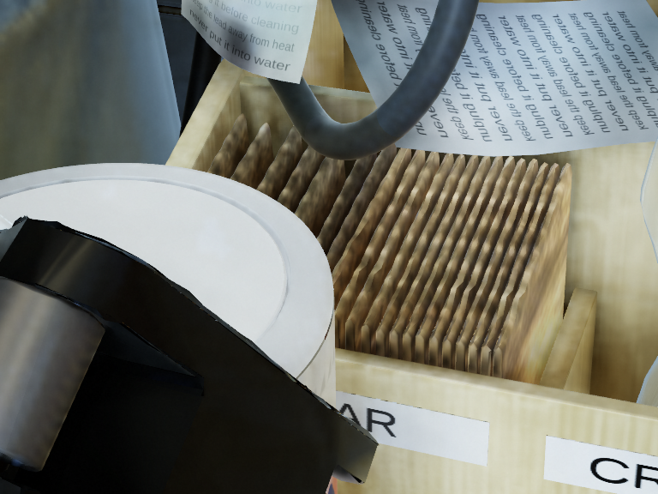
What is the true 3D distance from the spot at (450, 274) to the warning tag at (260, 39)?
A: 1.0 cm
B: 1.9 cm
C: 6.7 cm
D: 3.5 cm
C

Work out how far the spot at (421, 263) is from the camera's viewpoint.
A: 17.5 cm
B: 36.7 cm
B

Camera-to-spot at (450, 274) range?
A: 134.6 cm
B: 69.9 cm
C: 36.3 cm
C

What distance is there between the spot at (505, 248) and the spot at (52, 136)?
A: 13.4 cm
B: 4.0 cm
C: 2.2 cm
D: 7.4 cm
A

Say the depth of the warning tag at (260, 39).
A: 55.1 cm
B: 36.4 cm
B

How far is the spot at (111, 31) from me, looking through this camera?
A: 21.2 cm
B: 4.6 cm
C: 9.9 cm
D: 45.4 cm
D

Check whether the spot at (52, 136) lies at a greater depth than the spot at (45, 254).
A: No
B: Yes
B

